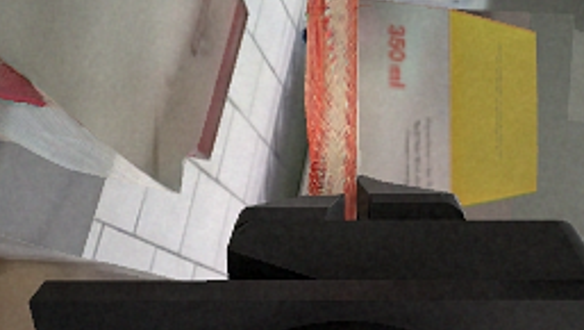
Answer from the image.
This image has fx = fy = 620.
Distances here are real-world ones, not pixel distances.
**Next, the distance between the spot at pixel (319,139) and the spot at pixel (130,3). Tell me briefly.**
My estimate is 13.5 inches.

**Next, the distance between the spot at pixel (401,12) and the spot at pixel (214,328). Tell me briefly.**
My estimate is 7.7 inches.

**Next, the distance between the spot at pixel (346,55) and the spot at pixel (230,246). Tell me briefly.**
My estimate is 2.7 inches.

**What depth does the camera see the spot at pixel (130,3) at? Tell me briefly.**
Around 17.9 inches.

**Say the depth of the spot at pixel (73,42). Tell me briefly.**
The camera is 15.8 inches from the spot at pixel (73,42).

